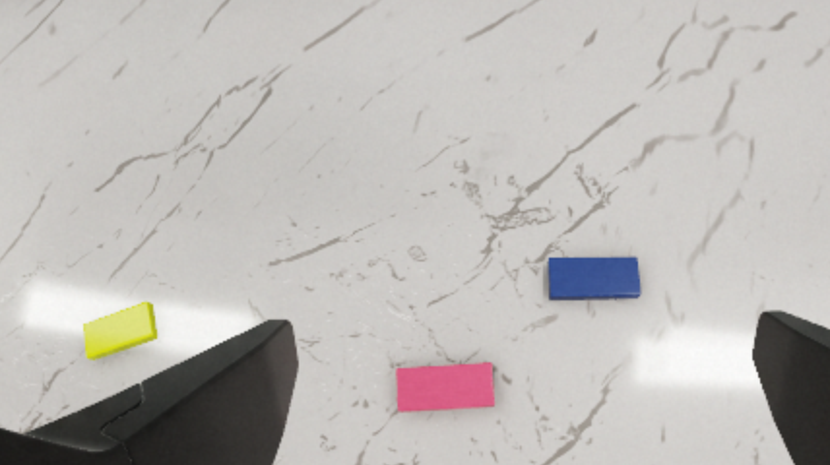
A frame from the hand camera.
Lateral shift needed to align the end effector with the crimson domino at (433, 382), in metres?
Maybe 0.030 m to the left.
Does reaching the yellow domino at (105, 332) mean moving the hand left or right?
left
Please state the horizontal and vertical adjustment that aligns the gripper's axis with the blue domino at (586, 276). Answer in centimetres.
The gripper should go 4.1 cm to the right and 5.9 cm down.
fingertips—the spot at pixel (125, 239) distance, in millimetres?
289 mm, roughly.
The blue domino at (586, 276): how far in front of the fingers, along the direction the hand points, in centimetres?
Estimated 17.1 cm.
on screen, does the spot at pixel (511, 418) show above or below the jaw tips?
The spot at pixel (511, 418) appears below the jaw tips in the image.
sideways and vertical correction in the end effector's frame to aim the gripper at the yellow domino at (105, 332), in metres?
The alignment correction needed for the yellow domino at (105, 332) in the gripper's frame is 0.205 m to the left and 0.084 m down.
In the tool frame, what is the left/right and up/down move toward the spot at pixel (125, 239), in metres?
The alignment correction needed for the spot at pixel (125, 239) in the gripper's frame is 0.208 m to the left and 0.048 m down.
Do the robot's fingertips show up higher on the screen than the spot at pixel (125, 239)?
No.
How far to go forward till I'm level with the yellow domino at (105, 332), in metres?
I'd say 0.153 m.
